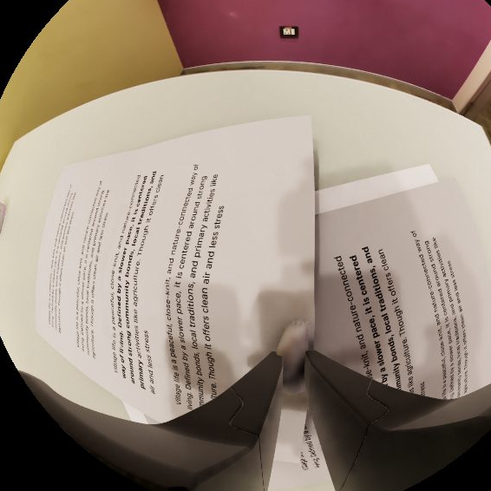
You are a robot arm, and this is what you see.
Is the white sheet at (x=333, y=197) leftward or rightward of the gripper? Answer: right
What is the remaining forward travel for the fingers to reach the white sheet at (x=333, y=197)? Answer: about 54 mm
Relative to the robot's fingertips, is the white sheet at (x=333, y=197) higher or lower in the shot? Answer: higher
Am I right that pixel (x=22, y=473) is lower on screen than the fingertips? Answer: yes
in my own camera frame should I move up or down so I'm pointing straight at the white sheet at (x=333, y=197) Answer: up
